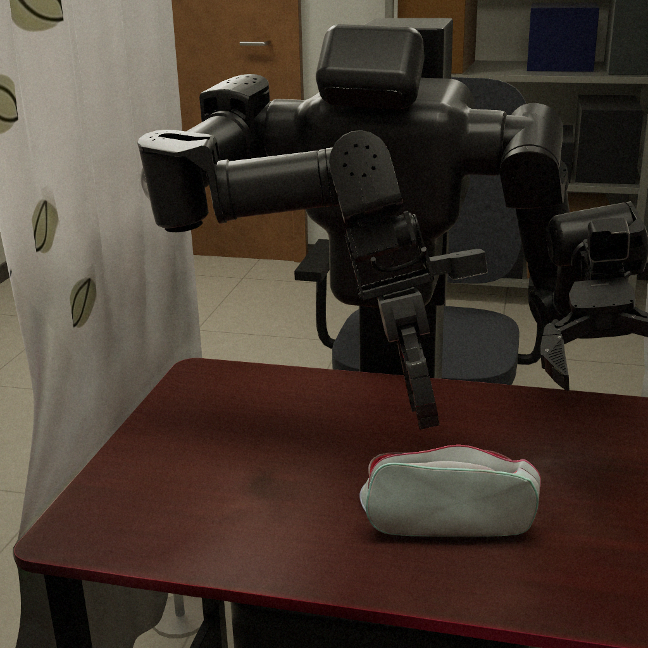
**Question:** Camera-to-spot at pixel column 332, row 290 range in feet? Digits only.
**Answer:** 5

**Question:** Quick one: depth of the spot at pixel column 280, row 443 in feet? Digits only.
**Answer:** 5

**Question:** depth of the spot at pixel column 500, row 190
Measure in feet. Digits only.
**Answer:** 8

